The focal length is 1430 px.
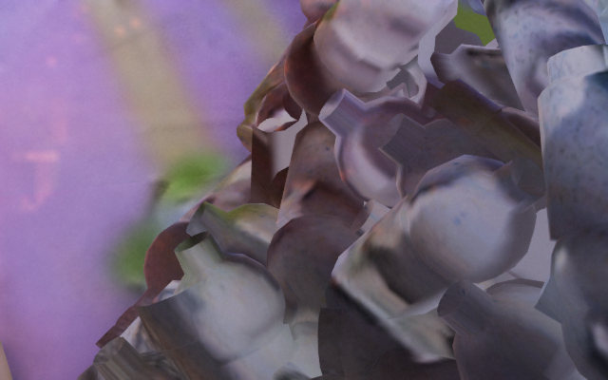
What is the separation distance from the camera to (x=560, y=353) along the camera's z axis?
39.7 centimetres

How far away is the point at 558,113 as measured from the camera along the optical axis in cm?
39.1

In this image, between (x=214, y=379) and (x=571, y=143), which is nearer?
(x=571, y=143)

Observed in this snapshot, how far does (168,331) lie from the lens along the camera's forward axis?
454mm

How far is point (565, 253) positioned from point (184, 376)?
0.141 m

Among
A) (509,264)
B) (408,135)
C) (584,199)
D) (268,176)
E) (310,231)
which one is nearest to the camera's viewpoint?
(584,199)

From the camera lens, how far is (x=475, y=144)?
43.2cm

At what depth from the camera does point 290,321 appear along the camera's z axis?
46.4 cm

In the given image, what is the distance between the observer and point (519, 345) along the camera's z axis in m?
0.394

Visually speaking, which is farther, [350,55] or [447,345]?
[350,55]

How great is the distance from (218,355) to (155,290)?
84mm

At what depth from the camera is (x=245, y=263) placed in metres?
0.460

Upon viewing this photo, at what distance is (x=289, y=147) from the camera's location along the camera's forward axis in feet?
1.675

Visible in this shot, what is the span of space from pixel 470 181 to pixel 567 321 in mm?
47

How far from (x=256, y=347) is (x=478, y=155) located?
3.70 inches

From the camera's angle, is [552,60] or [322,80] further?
[322,80]

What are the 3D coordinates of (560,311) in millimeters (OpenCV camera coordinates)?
(69, 33, 386)

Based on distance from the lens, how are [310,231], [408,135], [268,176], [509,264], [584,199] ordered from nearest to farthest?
1. [584,199]
2. [509,264]
3. [408,135]
4. [310,231]
5. [268,176]

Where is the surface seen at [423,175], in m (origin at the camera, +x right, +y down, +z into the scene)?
(0.036, -0.004, 0.434)

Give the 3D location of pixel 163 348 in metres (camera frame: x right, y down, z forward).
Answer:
(-0.045, 0.051, 0.459)

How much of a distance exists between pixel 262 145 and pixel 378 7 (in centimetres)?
7.2

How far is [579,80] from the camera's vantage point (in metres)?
0.389
